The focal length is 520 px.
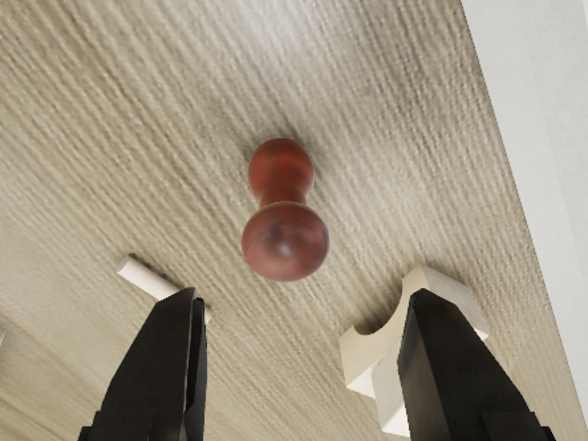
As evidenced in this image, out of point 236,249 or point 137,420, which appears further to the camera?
point 236,249

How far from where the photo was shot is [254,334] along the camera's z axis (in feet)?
0.845

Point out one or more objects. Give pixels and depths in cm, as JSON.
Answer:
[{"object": "dark red wooden peg", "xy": [297, 254], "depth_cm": 15.3}, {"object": "wooden round dowel", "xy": [163, 286], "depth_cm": 22.6}]

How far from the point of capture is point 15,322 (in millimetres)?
244

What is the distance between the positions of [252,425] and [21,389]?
0.134 meters

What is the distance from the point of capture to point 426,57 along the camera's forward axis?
0.590ft

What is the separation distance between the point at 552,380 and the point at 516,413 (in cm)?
22.3

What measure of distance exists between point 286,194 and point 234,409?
0.577 feet

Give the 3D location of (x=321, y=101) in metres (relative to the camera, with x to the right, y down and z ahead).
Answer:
(0.010, -0.042, 0.186)

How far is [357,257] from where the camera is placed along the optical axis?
0.757ft

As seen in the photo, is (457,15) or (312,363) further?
(312,363)

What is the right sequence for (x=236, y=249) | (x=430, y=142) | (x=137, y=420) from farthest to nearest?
(x=236, y=249) → (x=430, y=142) → (x=137, y=420)

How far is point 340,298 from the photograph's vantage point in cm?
24.5

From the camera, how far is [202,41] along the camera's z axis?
171 mm

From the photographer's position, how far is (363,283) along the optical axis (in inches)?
9.47

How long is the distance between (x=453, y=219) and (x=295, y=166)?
78 millimetres

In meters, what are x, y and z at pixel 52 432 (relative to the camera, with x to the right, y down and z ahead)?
(-0.147, 0.129, 0.302)

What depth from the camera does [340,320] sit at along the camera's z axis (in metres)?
0.255
